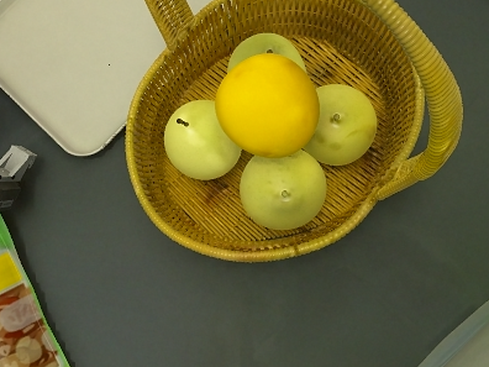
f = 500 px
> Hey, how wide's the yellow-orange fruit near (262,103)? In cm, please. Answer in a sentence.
The yellow-orange fruit near (262,103) has a width of 8.3 centimeters.
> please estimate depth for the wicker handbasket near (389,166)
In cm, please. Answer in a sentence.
The depth of the wicker handbasket near (389,166) is 41.3 centimeters.
